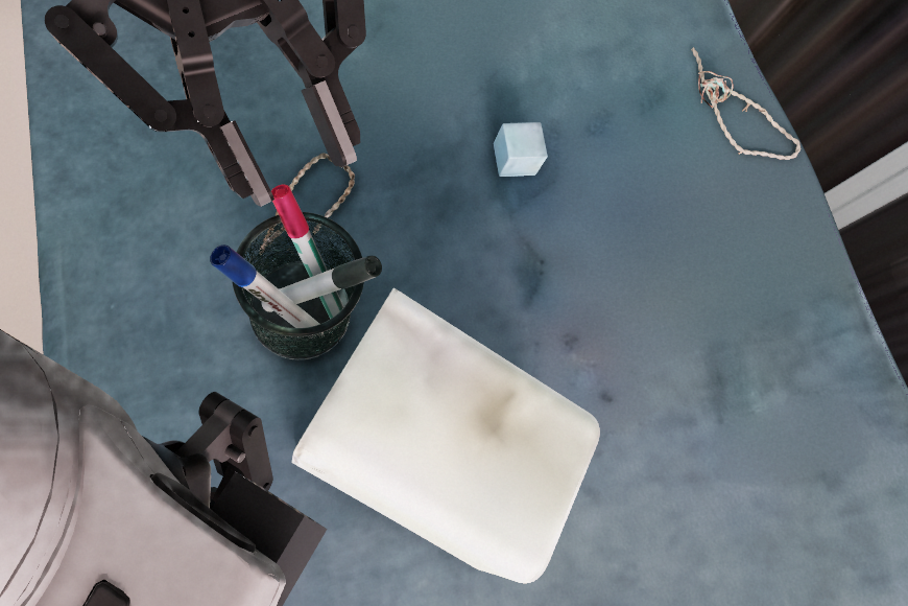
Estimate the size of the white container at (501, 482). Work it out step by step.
Physical span ≈ 15.7 cm
Edge pixels: (340, 373), (568, 514)
Span in the image = √((568 - 340)² + (514 - 373)²) = 268 px
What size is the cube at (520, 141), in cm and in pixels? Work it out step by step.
Physical span ≈ 4.6 cm
Edge pixels: (519, 123), (522, 175)
Span in the image = √((522 - 519)² + (175 - 123)²) = 52 px
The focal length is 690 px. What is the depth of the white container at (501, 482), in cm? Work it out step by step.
Distance from the camera = focal length × physical span / span in the image = 690 × 15.7 / 268 = 40.4 cm
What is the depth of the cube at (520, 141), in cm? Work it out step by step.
Distance from the camera = focal length × physical span / span in the image = 690 × 4.6 / 52 = 61.0 cm
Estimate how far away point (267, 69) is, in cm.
62.9
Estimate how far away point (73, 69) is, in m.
0.606
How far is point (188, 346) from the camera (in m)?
0.535
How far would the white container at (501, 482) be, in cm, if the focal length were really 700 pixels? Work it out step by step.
Distance from the camera = focal length × physical span / span in the image = 700 × 15.7 / 268 = 41.0 cm
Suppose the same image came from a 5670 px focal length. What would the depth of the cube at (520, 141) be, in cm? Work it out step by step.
Distance from the camera = focal length × physical span / span in the image = 5670 × 4.6 / 52 = 501.6 cm
